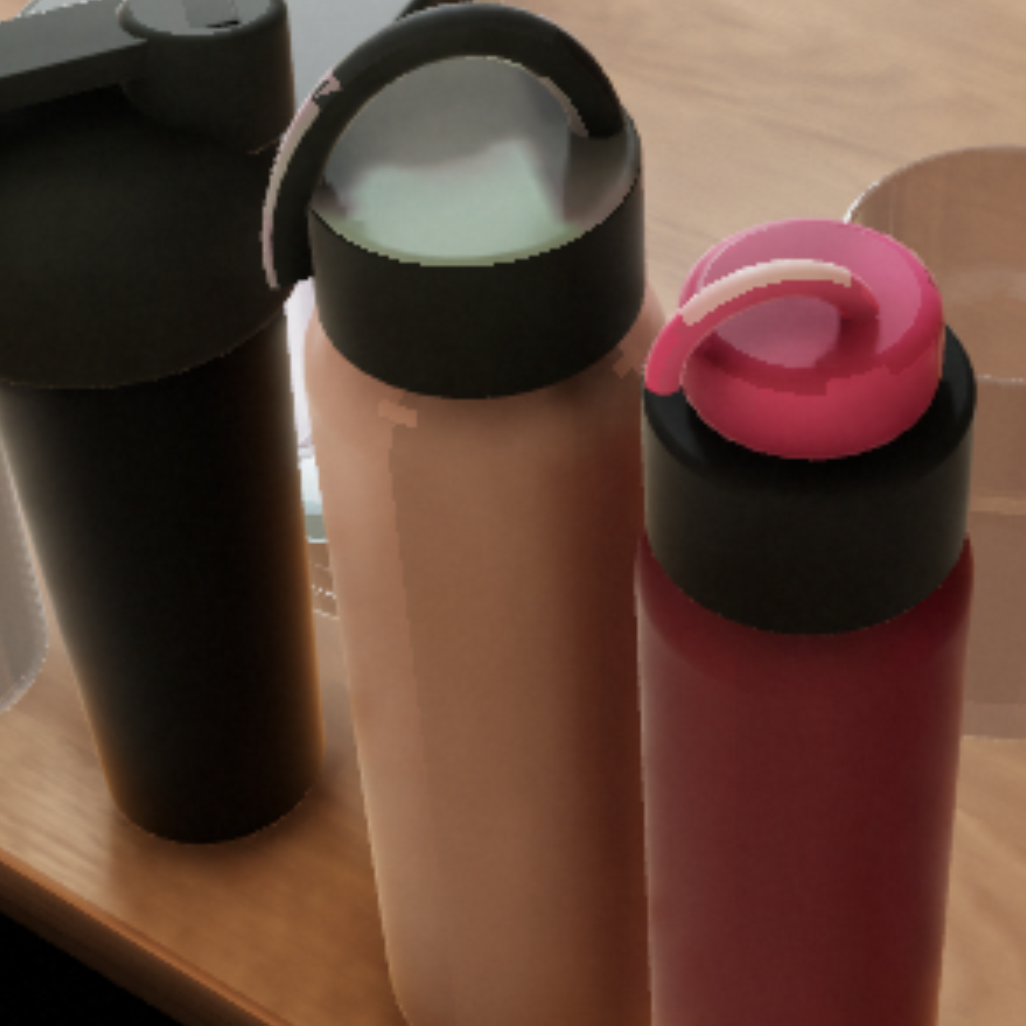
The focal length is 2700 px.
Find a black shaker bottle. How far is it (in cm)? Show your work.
Pixel: (159, 681)
Opposite edges: (56, 620), (307, 562)
Span in the image = √((307 - 56)² + (620 - 562)²) = 258 px
True span ≈ 5.6 cm
Distance = focal length · true span / span in the image = 2700 · 5.6 / 258 = 58.6 cm
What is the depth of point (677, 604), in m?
0.453
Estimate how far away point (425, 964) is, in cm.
57.7
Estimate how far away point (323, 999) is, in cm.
61.7
